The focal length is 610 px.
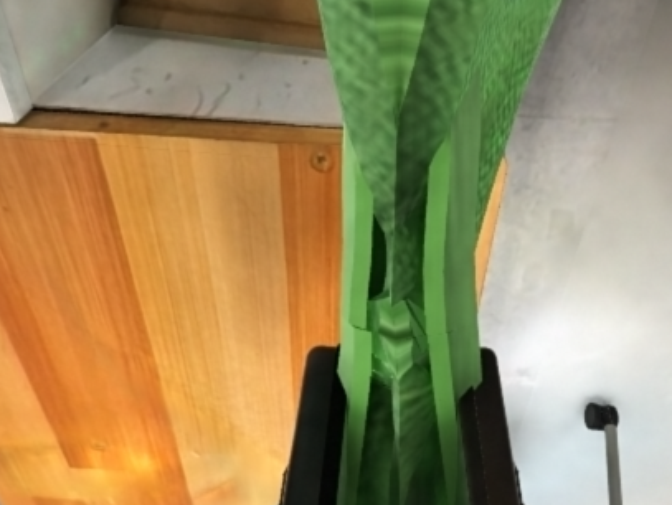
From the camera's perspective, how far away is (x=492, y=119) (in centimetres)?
9.1

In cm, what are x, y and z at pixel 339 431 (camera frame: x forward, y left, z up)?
(8.5, -0.1, -2.4)

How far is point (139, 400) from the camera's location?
0.30m

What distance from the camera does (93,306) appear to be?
26.0 cm

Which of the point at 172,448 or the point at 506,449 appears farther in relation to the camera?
the point at 172,448

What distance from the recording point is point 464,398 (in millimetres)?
86

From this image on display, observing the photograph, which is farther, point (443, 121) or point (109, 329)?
point (109, 329)

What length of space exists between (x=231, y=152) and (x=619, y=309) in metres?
0.95

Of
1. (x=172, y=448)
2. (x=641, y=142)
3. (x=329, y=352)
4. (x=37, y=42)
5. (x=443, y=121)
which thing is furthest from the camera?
(x=641, y=142)

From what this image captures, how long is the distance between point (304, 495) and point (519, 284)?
3.135 ft

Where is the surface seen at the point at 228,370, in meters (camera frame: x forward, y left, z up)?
(0.279, 0.046, -0.052)

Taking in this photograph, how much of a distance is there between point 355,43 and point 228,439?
0.27 m

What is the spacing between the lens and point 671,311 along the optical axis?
0.99 meters

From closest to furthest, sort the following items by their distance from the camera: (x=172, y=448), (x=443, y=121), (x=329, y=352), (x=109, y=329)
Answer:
(x=443, y=121), (x=329, y=352), (x=109, y=329), (x=172, y=448)

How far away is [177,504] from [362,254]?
0.32 m

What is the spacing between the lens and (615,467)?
1.04 metres

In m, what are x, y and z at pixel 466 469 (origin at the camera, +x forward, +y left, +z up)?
(0.077, -0.017, -0.027)

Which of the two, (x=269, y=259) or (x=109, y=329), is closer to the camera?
(x=269, y=259)

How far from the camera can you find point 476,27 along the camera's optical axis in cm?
7.0

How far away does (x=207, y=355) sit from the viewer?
274mm

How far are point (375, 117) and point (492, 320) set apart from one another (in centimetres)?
101.3

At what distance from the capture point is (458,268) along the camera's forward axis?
0.268 ft

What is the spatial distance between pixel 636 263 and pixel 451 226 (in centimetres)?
97.0
